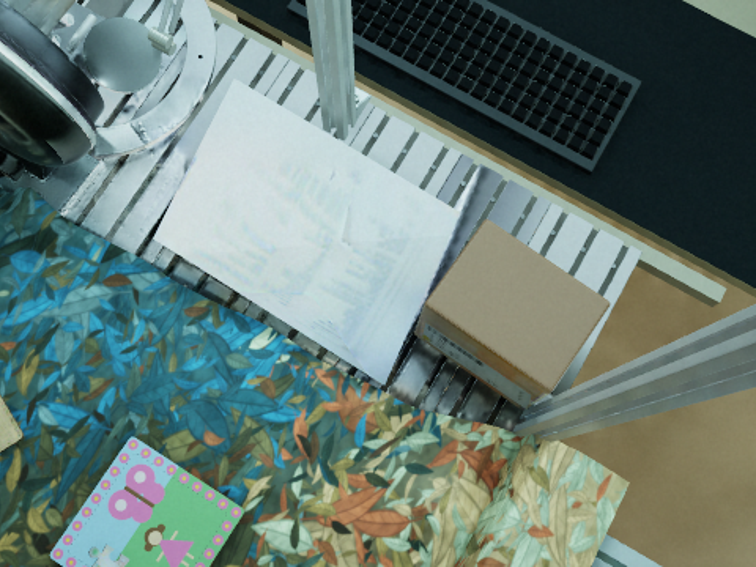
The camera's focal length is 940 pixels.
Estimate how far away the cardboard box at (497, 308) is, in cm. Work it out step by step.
Physical size ~ 14.8 cm
Endpoints: (445, 273), (573, 360)
Size in pixels = sqrt((573 - 445)**2 + (360 - 273)**2) = 155 px
Distance = focal length * physical size / size in pixels = 940 * 14.8 / 155 = 89.8 cm
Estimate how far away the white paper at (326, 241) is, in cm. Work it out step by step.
Physical size ~ 29.6 cm
Endpoints: (192, 161), (421, 298)
Size in pixels = sqrt((421 - 192)**2 + (298 - 161)**2) = 267 px
Distance = focal length * physical size / size in pixels = 940 * 29.6 / 267 = 104.2 cm
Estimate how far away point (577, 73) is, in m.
1.149
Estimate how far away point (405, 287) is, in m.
1.025
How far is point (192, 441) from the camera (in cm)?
101.3
